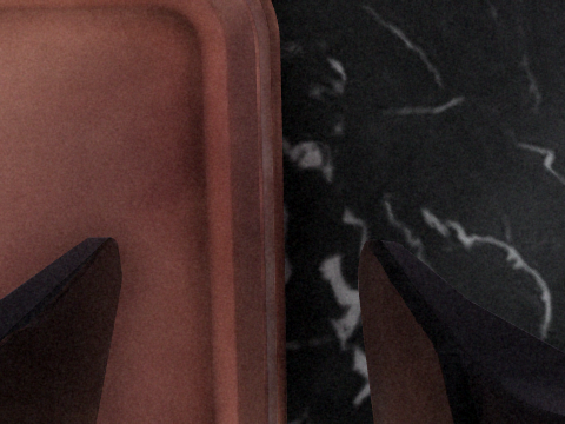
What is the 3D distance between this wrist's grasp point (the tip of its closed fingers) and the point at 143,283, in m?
0.033

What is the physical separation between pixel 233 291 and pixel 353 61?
5.9 centimetres

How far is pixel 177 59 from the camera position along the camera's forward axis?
0.158 m

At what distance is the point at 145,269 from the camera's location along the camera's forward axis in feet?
0.549

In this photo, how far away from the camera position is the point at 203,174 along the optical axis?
16.3cm

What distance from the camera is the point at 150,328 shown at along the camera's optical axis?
0.558ft

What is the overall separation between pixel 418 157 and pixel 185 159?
0.173 feet

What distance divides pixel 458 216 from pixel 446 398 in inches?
3.98

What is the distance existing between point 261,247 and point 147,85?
0.039 m

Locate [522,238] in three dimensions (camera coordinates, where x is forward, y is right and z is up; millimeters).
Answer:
(187, 53, -6)

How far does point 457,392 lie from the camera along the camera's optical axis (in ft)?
0.291

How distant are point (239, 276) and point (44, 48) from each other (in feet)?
0.189

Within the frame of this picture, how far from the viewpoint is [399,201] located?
0.185 metres

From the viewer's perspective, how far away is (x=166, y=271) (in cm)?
16.7

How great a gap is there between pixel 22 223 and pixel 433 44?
0.304ft

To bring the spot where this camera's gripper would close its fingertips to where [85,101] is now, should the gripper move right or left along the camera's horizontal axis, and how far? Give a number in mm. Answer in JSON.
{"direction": "left", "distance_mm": 31}

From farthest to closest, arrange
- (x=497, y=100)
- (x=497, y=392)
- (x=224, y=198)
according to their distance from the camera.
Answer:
1. (x=497, y=100)
2. (x=224, y=198)
3. (x=497, y=392)

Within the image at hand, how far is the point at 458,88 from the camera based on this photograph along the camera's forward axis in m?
0.179

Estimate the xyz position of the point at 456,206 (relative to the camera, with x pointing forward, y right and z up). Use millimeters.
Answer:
(185, 38, 1)

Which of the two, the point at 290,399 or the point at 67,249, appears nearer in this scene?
the point at 67,249

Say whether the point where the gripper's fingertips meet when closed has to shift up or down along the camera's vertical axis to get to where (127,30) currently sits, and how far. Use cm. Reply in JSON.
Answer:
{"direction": "up", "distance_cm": 3.8}

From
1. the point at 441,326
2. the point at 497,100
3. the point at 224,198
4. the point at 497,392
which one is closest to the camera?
the point at 497,392

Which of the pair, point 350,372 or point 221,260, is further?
point 350,372

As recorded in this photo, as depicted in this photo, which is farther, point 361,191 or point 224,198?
point 361,191

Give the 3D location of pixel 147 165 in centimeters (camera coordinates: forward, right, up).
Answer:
(16.2, -2.6, 0.9)

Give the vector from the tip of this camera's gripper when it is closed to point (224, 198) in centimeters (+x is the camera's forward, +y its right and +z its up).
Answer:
(0.6, -0.3, 0.6)

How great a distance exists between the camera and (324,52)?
177mm
